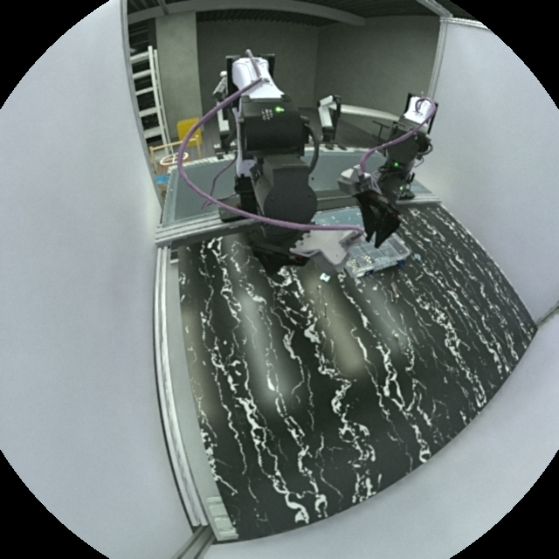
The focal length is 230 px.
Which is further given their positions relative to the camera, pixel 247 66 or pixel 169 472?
pixel 169 472

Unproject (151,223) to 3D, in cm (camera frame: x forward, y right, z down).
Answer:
(64.2, -42.0, -18.5)

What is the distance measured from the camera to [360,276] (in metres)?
0.547

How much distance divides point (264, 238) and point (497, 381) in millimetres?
680

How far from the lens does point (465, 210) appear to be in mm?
752

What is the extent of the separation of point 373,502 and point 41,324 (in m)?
0.576

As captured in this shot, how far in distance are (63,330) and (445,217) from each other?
1.190 meters

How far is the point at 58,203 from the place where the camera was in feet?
0.621

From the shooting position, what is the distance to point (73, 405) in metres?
0.152

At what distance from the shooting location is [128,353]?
13.30 inches

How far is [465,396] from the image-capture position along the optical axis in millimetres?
342

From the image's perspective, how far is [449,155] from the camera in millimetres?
734

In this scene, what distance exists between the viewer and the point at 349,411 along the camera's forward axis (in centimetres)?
35.0

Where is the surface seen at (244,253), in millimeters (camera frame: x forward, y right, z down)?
(582, -90, -67)

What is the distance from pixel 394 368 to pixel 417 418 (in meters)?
0.124

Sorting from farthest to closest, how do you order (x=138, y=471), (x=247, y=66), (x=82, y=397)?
(x=247, y=66), (x=138, y=471), (x=82, y=397)

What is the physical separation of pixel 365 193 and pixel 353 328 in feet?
0.920

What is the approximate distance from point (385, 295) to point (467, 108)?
952 millimetres

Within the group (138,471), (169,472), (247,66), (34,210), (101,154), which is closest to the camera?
(34,210)

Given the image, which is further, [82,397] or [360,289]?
[360,289]

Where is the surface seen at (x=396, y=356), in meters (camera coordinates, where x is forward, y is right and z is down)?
(0.416, 0.248, 0.164)

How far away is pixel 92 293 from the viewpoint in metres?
0.265

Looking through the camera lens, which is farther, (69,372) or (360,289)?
(360,289)
